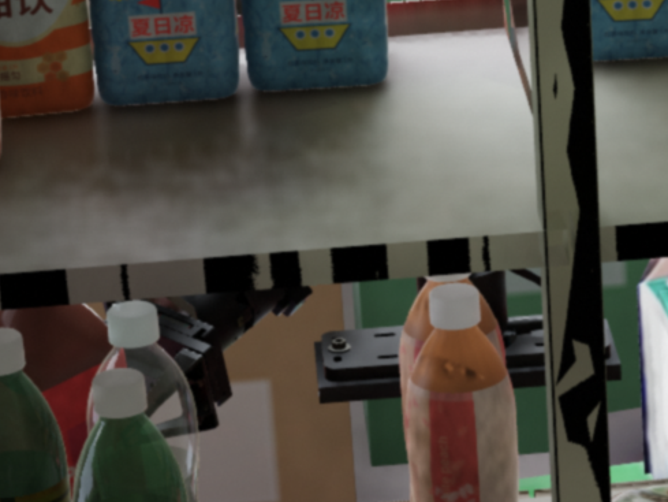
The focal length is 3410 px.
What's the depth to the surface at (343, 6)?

Roughly 1.99 m from the viewpoint.

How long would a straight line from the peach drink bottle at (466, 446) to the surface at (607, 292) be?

Roughly 2.27 m.

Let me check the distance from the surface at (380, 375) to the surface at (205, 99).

roughly 0.41 m

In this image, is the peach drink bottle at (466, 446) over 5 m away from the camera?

Nope

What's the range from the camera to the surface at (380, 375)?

2.36 m, roughly.

